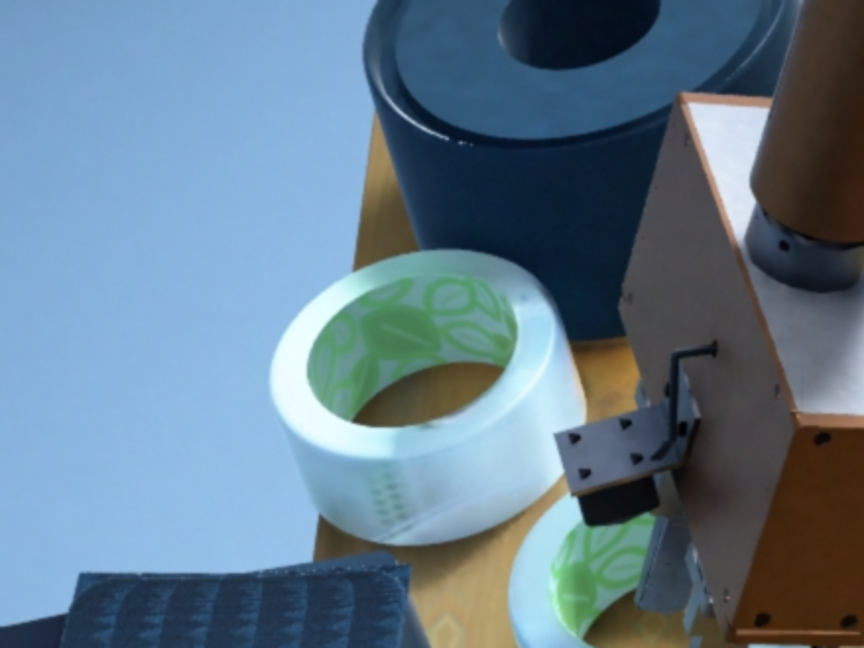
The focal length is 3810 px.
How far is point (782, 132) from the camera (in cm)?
105.8
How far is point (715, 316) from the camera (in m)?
1.107
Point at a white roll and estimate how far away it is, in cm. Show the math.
Position in the image: (475, 304)
Edges: (285, 445), (570, 350)
Size in pixels = √((570 - 285)² + (445 - 350)²) = 300 px
Actual size ≈ 10.5 cm
Depth = focal length · actual size / size in pixels = 3810 · 10.5 / 300 = 133.3 cm
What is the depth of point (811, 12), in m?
1.035
